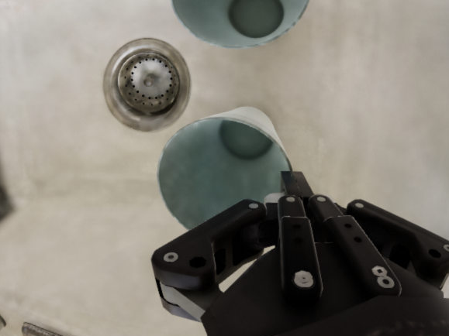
From the fingertips, the distance to the metal sink strainer at (150, 75) comes to 25.0 centimeters.
